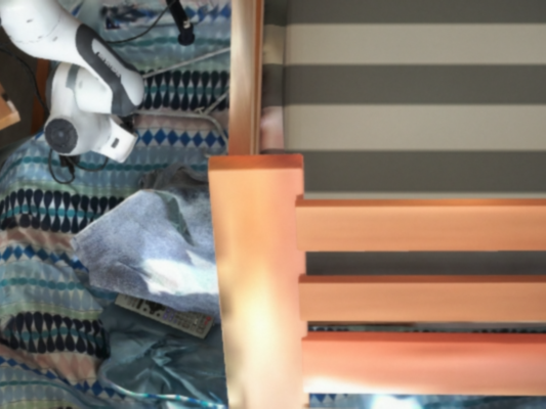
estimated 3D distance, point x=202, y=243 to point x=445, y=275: 1.1 m.
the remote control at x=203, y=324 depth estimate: 4.5 m.
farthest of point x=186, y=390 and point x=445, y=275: Point x=186, y=390.
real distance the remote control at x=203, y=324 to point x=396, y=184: 1.0 m.
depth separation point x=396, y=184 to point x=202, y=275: 0.9 m.
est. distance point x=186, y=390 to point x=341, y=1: 1.0 m.
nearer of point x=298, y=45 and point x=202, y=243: Point x=298, y=45.
